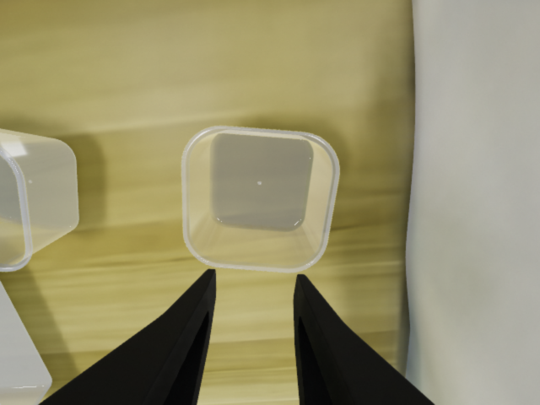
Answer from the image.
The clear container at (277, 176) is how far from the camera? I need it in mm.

Looks like 213 mm.

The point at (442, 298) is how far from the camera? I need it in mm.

Looks like 205 mm.

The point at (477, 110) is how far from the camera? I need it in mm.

Looks like 147 mm.

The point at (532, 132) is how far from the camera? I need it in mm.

Looks like 123 mm.

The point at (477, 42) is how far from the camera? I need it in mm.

Looks like 137 mm.

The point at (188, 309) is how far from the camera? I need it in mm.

Looks like 72 mm.

